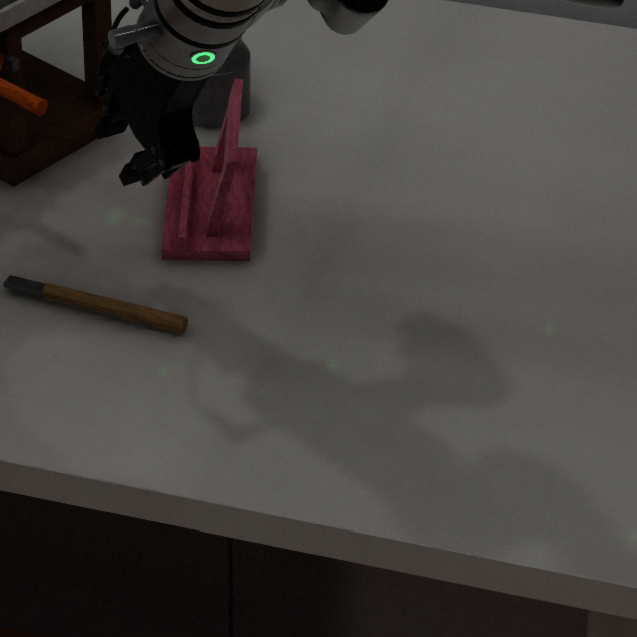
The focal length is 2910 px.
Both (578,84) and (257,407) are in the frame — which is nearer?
(257,407)

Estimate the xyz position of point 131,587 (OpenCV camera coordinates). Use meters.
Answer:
(-0.168, 0.241, 2.620)

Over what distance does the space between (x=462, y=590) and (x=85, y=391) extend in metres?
0.791

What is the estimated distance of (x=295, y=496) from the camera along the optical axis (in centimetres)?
170.8

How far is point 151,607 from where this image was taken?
8.617 feet

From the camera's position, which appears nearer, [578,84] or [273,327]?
[273,327]

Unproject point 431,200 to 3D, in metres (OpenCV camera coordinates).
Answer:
(0.076, -0.079, 1.956)

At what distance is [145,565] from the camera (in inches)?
102.30

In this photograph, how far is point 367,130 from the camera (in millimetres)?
2026

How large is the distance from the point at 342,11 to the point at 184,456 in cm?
28.5

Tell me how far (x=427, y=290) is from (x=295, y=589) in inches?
29.07

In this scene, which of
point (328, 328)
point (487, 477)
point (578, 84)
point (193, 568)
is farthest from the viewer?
point (193, 568)

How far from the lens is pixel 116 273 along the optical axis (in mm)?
1886

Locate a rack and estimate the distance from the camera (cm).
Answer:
(229, 178), 187.2 cm

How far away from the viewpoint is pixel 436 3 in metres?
2.165

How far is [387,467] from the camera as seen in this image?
1.731 meters

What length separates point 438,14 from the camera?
2152mm

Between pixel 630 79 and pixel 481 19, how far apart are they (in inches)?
5.17
